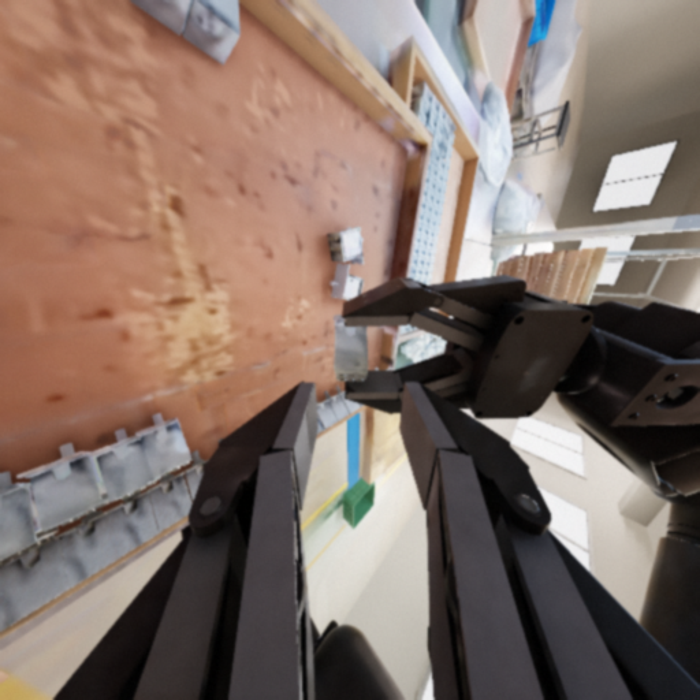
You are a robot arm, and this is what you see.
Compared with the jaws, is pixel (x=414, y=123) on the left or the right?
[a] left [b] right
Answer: b
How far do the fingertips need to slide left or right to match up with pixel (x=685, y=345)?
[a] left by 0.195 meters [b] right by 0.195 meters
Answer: b
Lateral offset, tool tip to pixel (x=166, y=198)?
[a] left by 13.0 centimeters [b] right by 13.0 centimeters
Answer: a
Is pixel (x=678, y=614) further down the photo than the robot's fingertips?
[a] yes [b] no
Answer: a
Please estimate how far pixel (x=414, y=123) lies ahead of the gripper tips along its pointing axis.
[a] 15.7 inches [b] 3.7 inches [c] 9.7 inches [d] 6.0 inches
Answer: c
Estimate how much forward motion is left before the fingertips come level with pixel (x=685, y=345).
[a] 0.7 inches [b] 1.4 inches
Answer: b
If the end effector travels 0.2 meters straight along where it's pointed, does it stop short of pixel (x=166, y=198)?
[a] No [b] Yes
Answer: a
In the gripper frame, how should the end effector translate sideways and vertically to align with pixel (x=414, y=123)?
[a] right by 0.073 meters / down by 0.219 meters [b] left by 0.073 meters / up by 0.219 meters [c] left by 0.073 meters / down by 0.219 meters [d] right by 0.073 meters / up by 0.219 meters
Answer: d
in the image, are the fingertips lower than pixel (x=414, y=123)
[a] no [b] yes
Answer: b
